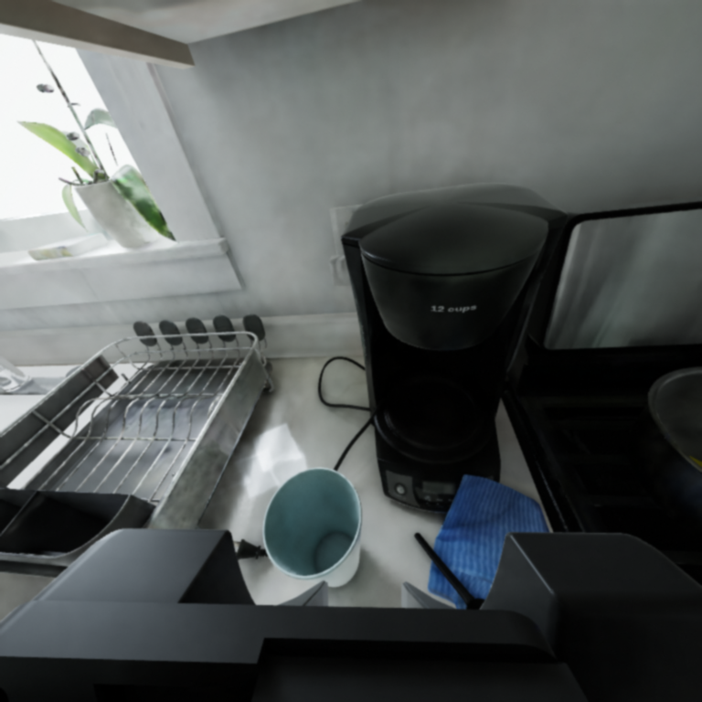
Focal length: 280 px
Please tell me the depth of the potted orchid near 131,203 as seen from the camera. -> about 45.2 cm
distance camera the silver dish rack near 209,400 -> about 53.8 cm
How far is the white slab near 93,243 beyond the black coffee scoop near 449,576 as seen from the camera? -> about 26.2 cm
distance the pale teal cup near 299,508 and the black coffee scoop near 449,576 -> about 17.1 cm
Camera distance of the stove near 550,442? -> about 36.5 cm
What depth does the camera see the spot at pixel 388,243 at? -> about 23.3 cm
What depth would a depth sensor at the camera report for the pale teal cup near 299,508? -> about 30.0 cm
If I'm looking through this camera, how far away is the black coffee maker near 440,386? -> about 44.2 cm
